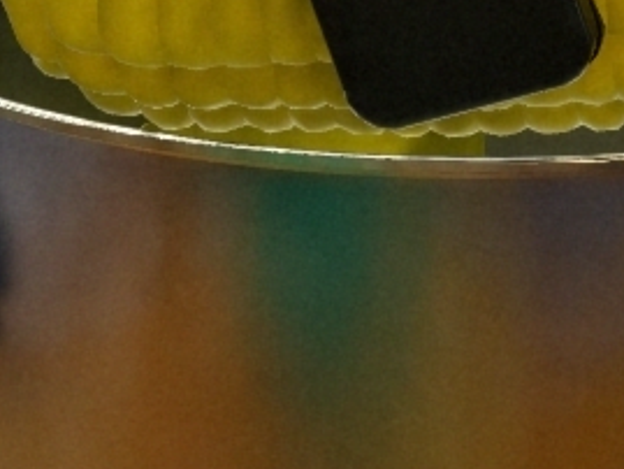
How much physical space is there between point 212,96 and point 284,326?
32mm

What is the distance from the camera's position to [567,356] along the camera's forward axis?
1.120ft

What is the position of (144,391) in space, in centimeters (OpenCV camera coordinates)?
(-1.4, 1.3, 35.2)

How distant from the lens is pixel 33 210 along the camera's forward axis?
353mm

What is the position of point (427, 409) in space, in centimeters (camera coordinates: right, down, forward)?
(0.9, 1.4, 34.4)

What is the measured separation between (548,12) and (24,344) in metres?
0.053

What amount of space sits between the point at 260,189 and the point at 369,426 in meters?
0.022

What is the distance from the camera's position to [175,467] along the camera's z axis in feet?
1.160

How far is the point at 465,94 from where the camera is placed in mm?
356

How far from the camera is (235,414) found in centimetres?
34.9

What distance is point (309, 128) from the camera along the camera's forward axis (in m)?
0.374

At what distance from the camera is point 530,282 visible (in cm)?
33.9

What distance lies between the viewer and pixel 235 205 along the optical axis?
34.2 centimetres

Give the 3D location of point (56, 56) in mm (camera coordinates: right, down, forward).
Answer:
(-23, -16, 374)

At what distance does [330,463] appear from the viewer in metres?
0.348

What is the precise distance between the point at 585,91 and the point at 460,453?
0.036 meters
